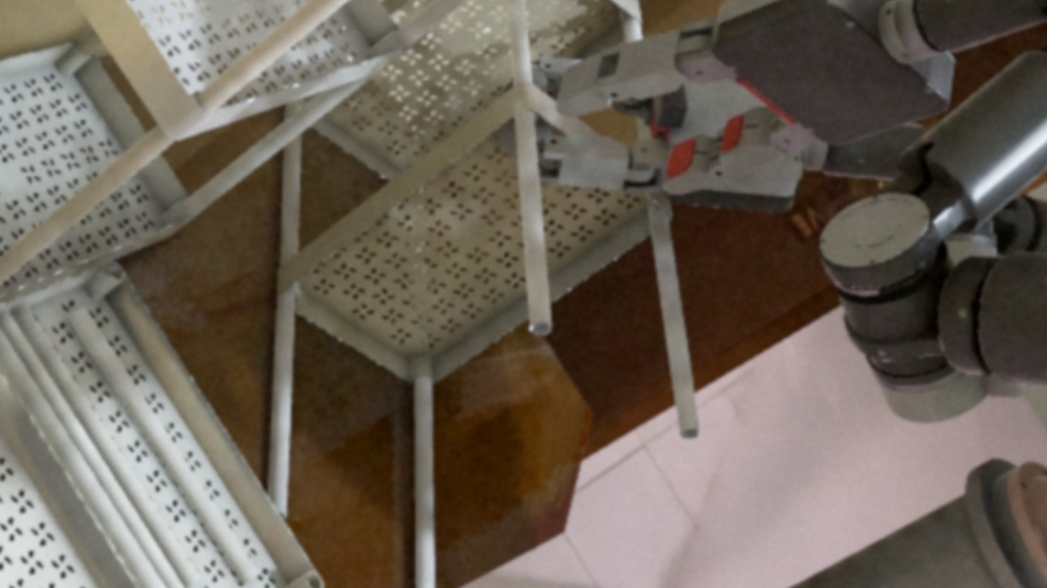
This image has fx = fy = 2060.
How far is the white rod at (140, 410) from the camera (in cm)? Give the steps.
Real size: about 25.9 cm
Endpoints: (75, 311), (252, 580)
Size in the image = sqrt((252 - 75)^2 + (580 - 311)^2) = 322 px
Distance from the camera = focal length * real size / size in the image = 2060 * 25.9 / 322 = 165.7 cm
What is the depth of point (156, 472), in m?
1.665
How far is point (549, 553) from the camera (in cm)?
340.2
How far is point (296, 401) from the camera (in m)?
1.850
